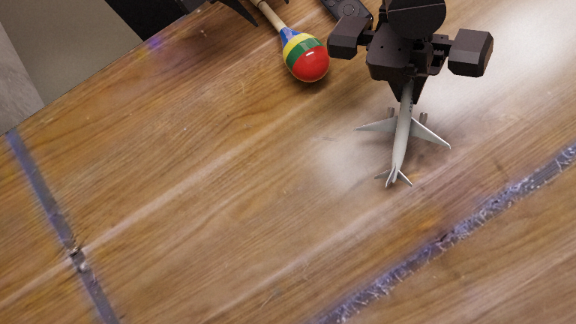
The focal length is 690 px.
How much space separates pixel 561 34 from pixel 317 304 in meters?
0.48

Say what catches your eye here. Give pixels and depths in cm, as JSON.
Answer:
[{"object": "toy airplane", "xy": [405, 118], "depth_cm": 86.4}, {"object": "maraca", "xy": [312, 55], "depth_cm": 90.9}]

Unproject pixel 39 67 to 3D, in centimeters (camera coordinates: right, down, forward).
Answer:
(-72.9, -27.6, 203.5)

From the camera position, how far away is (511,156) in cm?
89.2

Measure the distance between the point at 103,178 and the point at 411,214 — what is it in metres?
0.43

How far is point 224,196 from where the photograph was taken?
94.5 centimetres

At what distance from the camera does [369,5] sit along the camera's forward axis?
0.97 metres

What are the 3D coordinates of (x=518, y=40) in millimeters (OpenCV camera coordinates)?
(307, -162, 924)

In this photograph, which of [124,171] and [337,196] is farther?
[124,171]

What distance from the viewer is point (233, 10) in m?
1.00

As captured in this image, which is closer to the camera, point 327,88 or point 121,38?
point 327,88

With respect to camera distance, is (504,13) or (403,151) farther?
(504,13)

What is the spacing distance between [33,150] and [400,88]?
53.6 cm

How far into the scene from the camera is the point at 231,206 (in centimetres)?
94.0

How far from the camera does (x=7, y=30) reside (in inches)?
81.96

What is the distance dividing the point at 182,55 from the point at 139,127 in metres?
0.12

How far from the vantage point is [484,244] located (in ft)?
2.87

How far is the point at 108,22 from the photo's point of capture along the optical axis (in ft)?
6.66
